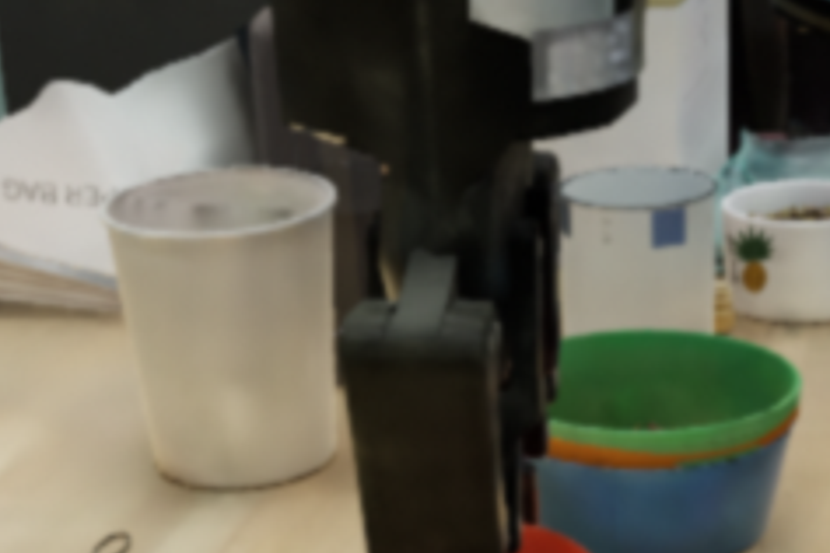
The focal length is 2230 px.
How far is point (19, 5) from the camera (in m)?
1.77
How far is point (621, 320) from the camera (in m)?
1.02
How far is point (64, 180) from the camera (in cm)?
118.6
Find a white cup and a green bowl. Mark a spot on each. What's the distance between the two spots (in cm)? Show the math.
White cup: pixel (208, 274), depth ≈ 91.6 cm
Green bowl: pixel (744, 386), depth ≈ 91.4 cm
Difference in the image plane ≈ 22.4 cm
Depth difference = 91.6 - 91.4 = 0.2 cm
Distance = √(difference in the image plane² + depth difference²) = √(22.4² + 0.2²) = 22.4 cm
